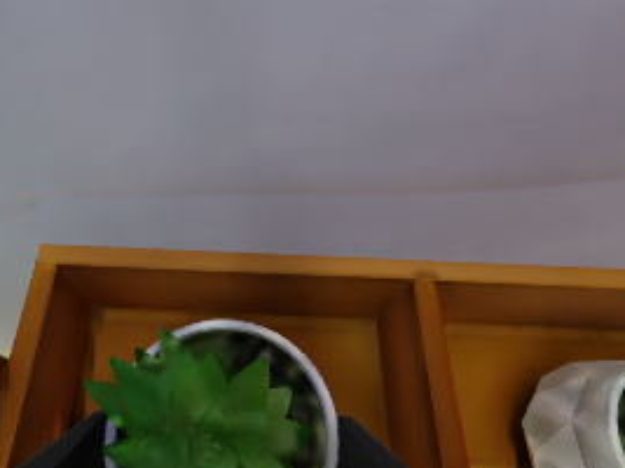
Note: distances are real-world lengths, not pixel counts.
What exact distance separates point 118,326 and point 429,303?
0.394 feet

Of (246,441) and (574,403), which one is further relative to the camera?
(574,403)

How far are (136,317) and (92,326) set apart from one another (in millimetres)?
18

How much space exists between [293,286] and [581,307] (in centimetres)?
11.2

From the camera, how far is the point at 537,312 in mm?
185

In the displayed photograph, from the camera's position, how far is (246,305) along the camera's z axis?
0.553 feet

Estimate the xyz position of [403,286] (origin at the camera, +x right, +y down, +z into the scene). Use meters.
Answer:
(0.030, 0.021, 0.158)

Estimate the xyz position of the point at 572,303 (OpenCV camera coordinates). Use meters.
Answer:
(0.093, 0.029, 0.177)

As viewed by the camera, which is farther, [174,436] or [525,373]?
[525,373]

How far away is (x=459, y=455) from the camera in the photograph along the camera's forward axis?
12.6cm

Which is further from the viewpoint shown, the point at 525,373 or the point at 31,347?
the point at 525,373

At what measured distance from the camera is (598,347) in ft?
0.658

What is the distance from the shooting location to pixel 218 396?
0.094 meters

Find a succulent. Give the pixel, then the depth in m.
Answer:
(174, 452), 0.079 m

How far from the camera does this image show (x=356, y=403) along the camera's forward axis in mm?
167

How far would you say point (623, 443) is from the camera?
14.0 cm

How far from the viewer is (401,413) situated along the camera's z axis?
15.4cm
